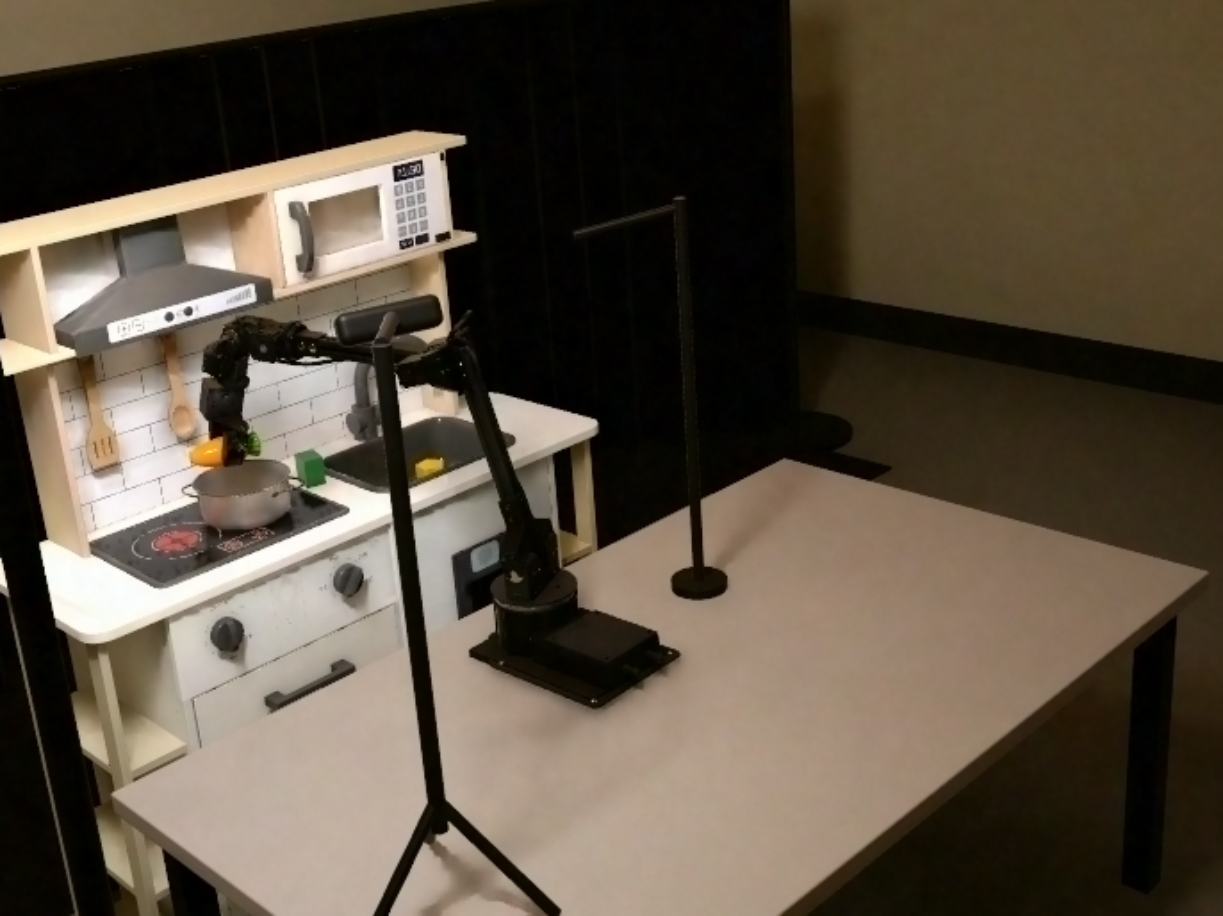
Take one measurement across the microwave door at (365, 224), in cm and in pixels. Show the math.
Real size ≈ 12.2 cm
Edges: (353, 171), (374, 259)
Size in the image = sqrt((374 - 353)^2 + (259 - 171)^2) = 90 px
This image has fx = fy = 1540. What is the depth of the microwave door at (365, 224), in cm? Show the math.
Distance from the camera = focal length * real size / size in the image = 1540 * 12.2 / 90 = 208.8 cm
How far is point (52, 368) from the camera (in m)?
1.787
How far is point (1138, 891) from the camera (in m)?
1.974
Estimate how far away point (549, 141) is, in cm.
328.7
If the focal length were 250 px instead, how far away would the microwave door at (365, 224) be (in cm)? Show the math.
Distance from the camera = focal length * real size / size in the image = 250 * 12.2 / 90 = 33.9 cm
